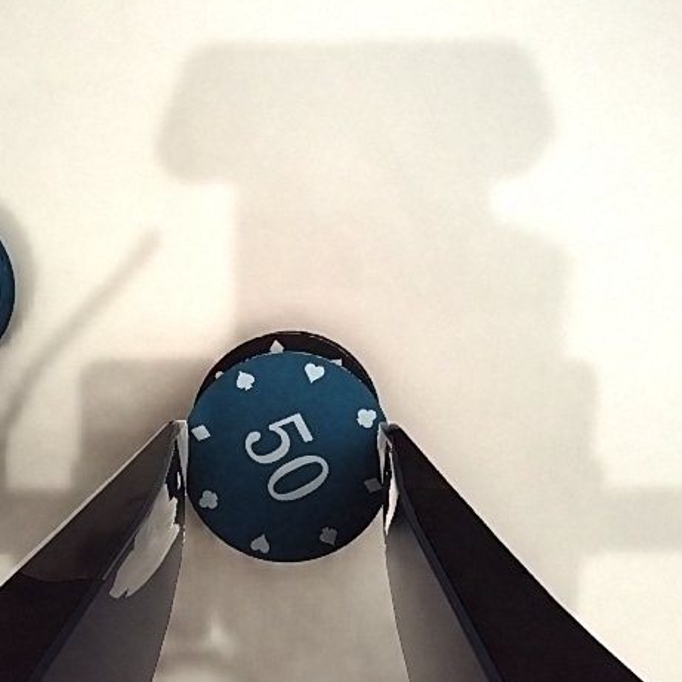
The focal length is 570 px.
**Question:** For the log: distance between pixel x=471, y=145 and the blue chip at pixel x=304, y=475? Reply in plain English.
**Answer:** Roughly 7.7 cm in a straight line.

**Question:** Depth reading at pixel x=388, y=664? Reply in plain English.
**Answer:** It's about 13.1 cm away.

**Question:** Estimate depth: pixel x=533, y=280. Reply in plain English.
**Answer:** 12.6 cm, roughly.

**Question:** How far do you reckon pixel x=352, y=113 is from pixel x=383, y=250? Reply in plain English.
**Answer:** Just about 3.0 cm.

